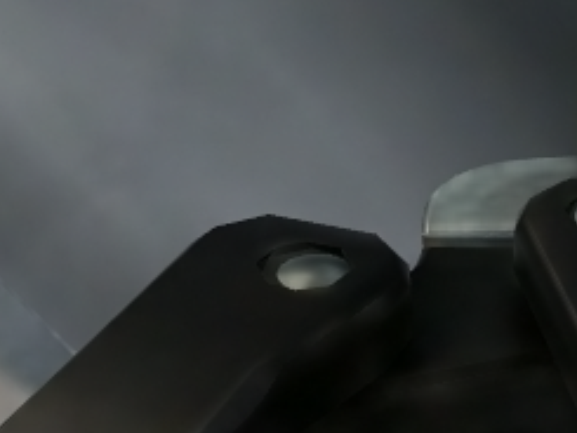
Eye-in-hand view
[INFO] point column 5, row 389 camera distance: 0.177 metres.
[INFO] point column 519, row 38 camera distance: 0.246 metres.
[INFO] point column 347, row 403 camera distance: 0.117 metres.
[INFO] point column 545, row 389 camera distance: 0.120 metres.
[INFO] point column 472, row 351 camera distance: 0.120 metres.
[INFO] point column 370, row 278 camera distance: 0.117 metres.
